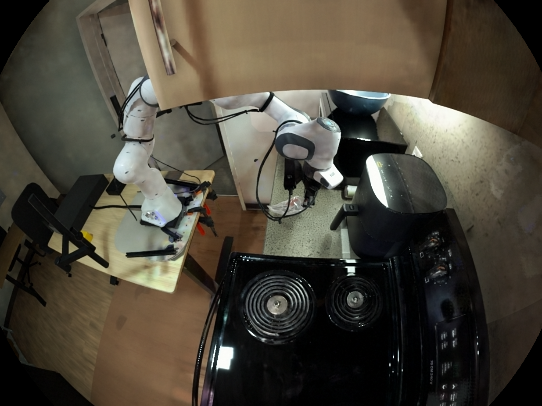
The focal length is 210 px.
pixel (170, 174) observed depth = 1130 millimeters
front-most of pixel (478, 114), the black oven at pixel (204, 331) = pixel (478, 114)
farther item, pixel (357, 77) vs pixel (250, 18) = pixel (357, 77)
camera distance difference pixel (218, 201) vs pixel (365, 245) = 1463 millimeters
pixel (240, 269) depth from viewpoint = 643 millimeters
